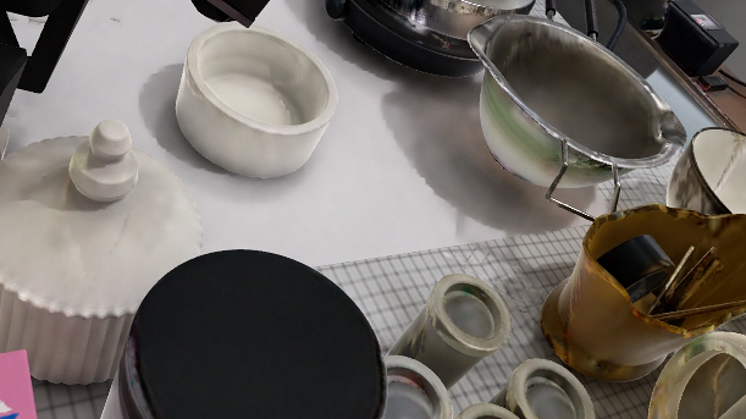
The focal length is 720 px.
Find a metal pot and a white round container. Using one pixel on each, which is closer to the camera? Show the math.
Metal pot: at (539, 83), depth ≈ 46.1 cm
White round container: at (260, 112), depth ≈ 37.5 cm
Comparison: 37.5 < 46.1
Closer: white round container
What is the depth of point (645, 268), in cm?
33.8
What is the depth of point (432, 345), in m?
0.273
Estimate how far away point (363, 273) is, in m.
0.337
